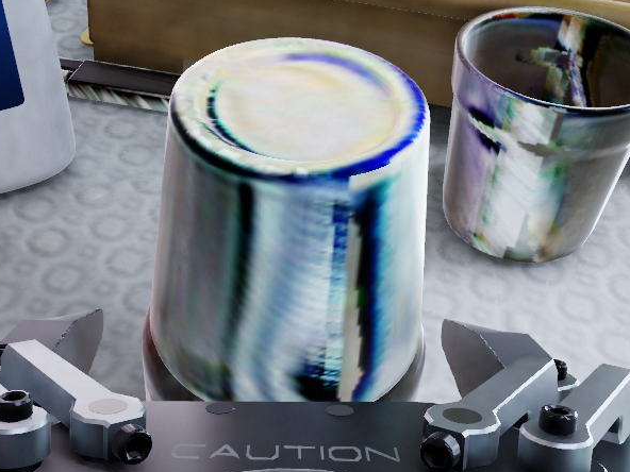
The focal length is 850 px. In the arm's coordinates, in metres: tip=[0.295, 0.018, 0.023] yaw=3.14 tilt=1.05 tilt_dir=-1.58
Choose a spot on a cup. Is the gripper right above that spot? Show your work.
Cup: pixel (563, 140)
Where the gripper would land: (268, 396)
Gap right in the picture ≈ 0.093 m
Gap up in the picture ≈ 0.062 m
Picture right, in the arm's axes = (cos(yaw), sin(yaw)) = (cos(3.14), sin(3.14)) = (-1.000, 0.002)
Picture up, in the arm's axes = (-sin(yaw), cos(yaw)) = (-0.002, -1.000)
Move = gap right * picture right + gap up * picture up = 0.093 * (-1.000, 0.002) + 0.062 * (-0.002, -1.000) = (-0.093, -0.062) m
Goal = tip + move = (0.295, 0.018) + (-0.093, -0.062) = (0.202, -0.044) m
Distance to move = sqrt((-0.093)^2 + (-0.062)^2) = 0.112 m
Lined up (within 0.02 m)? 0.112 >= 0.02, so no
